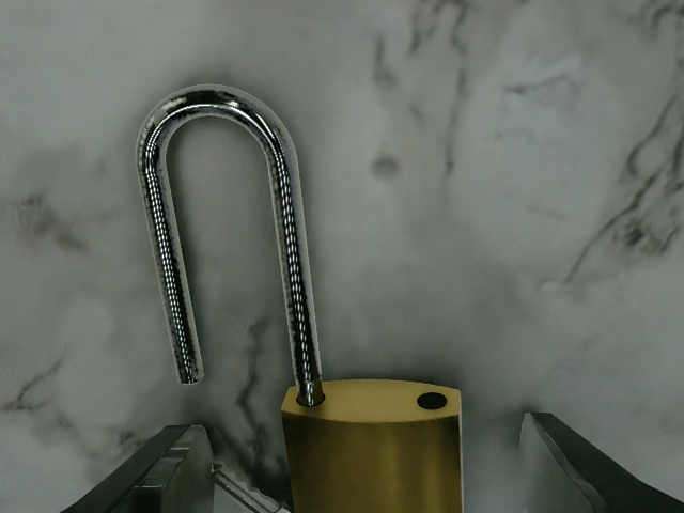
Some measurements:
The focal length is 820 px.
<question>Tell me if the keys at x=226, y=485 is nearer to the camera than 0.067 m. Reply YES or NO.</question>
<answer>NO</answer>
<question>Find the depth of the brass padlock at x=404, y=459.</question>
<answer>Approx. 0.137 m</answer>
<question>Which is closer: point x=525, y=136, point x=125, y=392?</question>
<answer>Point x=525, y=136</answer>
